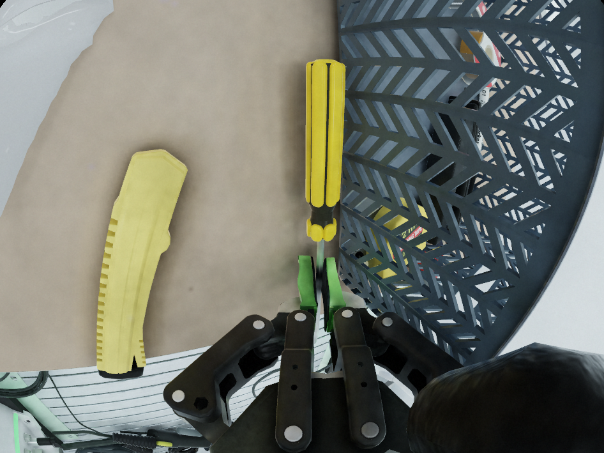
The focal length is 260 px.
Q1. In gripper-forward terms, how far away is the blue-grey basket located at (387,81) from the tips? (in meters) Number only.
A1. 0.047

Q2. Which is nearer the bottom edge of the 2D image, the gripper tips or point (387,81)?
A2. the gripper tips

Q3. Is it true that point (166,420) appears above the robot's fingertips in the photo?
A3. no

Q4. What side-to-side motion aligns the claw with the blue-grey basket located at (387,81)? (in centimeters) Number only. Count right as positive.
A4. 4.4

